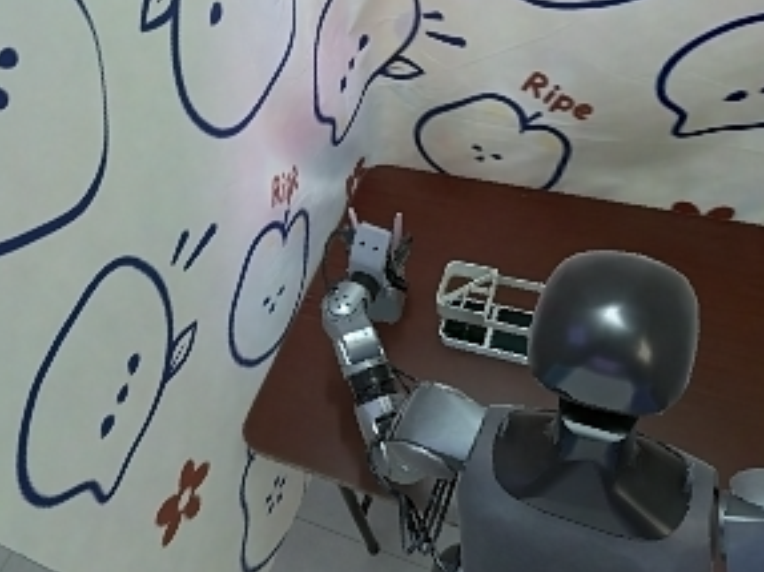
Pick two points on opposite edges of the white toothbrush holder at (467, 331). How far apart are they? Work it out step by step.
Physical span: about 13.1 cm
Edges: (476, 350), (496, 268)
Apparent span = sqrt((496 - 476)^2 + (350 - 268)^2) = 84 px
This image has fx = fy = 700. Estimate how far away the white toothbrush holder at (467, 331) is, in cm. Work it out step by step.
Distance = focal length * physical span / apparent span = 700 * 13.1 / 84 = 109.2 cm
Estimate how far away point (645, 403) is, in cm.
45.6
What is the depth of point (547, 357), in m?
0.48
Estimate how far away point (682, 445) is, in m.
0.93
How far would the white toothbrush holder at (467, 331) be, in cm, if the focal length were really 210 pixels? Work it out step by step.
Distance = focal length * physical span / apparent span = 210 * 13.1 / 84 = 32.8 cm
